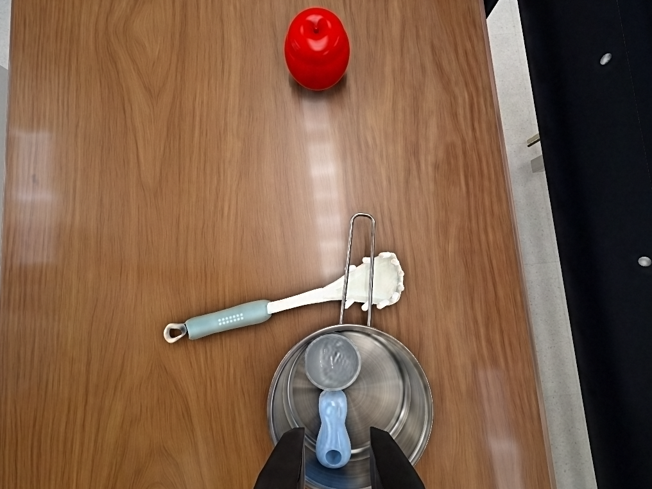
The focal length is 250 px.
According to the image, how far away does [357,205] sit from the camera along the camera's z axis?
18.3cm

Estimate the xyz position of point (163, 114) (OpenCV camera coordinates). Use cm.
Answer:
(-12.6, -10.1, 19.0)

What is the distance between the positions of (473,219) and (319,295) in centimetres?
12.6

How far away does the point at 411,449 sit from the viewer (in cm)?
14.6

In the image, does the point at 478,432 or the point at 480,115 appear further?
the point at 480,115

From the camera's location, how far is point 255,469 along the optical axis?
0.167 meters

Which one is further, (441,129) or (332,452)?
(441,129)

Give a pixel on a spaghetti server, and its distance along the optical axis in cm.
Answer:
(237, 321), 16.5 cm

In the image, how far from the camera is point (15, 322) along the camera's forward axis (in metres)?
0.176

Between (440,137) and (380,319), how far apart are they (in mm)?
144

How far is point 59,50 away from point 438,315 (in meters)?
0.358

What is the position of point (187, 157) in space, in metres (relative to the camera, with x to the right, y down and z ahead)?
(-0.105, -0.066, 0.187)

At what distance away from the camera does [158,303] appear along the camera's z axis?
0.177 meters

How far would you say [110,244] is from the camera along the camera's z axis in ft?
0.594

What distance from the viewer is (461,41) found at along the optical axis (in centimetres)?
19.5

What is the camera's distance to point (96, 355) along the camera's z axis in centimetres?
17.4

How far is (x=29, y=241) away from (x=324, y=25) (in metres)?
0.259

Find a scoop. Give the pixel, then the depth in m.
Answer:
(338, 364), 0.167 m
